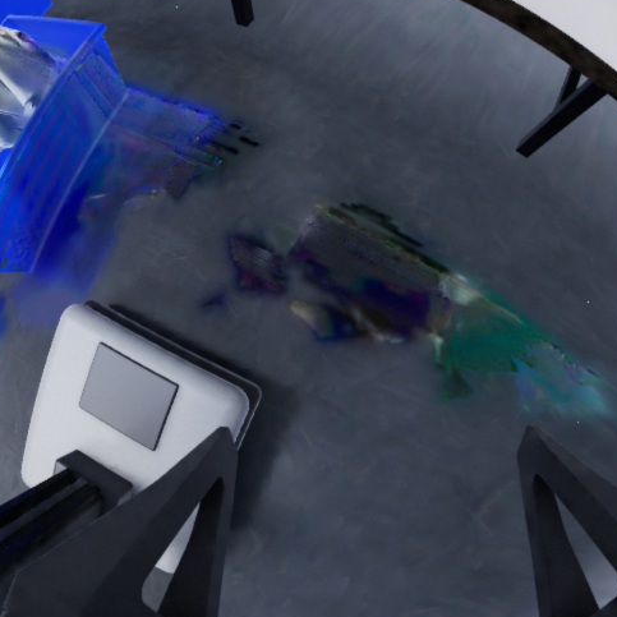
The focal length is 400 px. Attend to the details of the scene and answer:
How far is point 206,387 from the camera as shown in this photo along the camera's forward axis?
74.6 cm

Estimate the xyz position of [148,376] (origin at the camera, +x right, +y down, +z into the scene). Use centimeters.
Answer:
(-31.5, 12.5, 73.9)

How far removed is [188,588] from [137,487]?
2.555ft

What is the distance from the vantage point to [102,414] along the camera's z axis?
73.7 cm

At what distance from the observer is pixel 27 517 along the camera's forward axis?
1.501 feet

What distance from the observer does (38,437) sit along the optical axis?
0.745 m

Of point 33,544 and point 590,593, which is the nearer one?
point 590,593

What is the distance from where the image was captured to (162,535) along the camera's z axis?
0.071m

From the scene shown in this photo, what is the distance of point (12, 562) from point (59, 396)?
1.406 ft

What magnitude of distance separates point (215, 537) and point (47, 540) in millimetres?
594

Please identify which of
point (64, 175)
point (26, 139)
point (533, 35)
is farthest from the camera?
point (64, 175)

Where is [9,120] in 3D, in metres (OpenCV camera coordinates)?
(-0.798, -0.505, 0.782)

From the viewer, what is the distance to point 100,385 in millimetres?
741

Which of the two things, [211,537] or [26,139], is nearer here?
[211,537]

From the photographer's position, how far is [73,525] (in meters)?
0.536

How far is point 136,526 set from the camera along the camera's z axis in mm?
66

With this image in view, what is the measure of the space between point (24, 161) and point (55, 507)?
731mm
